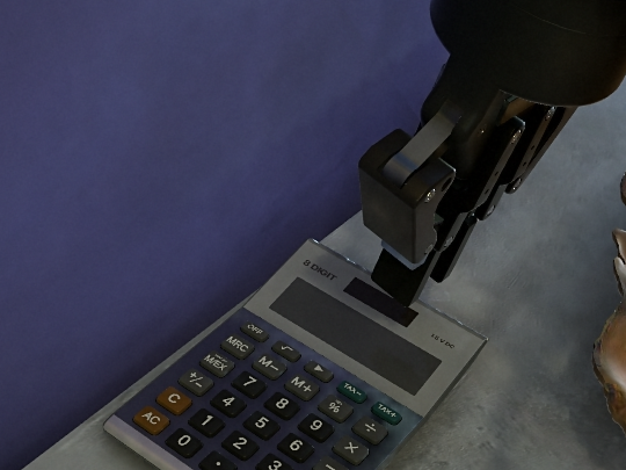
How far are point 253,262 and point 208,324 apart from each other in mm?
40

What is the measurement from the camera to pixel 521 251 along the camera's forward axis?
628 mm

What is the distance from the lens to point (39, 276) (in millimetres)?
462

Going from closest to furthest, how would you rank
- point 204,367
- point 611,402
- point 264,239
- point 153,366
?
point 611,402, point 204,367, point 153,366, point 264,239

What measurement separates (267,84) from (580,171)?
0.231 m

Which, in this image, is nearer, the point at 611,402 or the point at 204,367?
the point at 611,402

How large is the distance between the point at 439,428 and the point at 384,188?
146 mm

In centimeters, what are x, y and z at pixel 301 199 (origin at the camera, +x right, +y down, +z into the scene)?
(-0.6, -1.9, 63.3)

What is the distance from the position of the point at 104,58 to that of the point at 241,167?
137 millimetres

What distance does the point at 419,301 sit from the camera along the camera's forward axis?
54.6 centimetres

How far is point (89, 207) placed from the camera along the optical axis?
1.538 feet

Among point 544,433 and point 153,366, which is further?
point 153,366

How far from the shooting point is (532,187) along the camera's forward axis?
67.4cm

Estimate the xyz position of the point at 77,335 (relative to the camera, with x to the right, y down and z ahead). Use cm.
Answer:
(-9.9, 4.2, 50.5)

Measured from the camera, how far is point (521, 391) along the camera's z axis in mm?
547

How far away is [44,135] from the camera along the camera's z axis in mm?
424

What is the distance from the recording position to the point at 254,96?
21.24 inches
